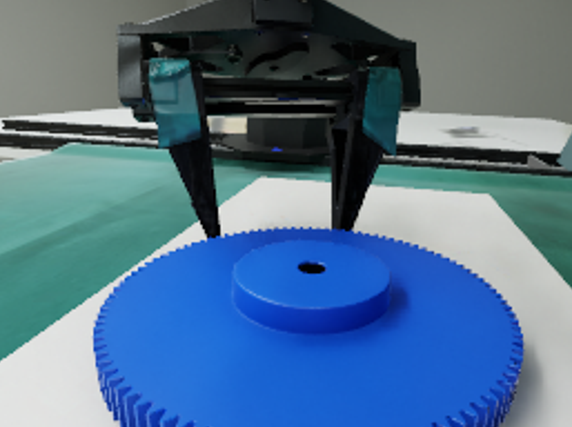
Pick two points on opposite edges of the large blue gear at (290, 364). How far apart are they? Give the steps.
Physical size ≈ 12.2 cm
Endpoints: (96, 364), (520, 364)
Size in pixels = 520 − 96 = 424 px
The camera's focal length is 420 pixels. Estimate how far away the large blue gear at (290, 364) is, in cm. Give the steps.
Distance = focal length × physical size / size in pixels = 420 × 12.2 / 424 = 12.1 cm
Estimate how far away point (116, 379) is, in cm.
11.2
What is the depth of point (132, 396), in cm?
10.6
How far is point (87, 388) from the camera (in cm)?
12.8
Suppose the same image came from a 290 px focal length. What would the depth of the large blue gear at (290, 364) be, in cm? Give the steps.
Distance = focal length × physical size / size in pixels = 290 × 12.2 / 424 = 8.3 cm
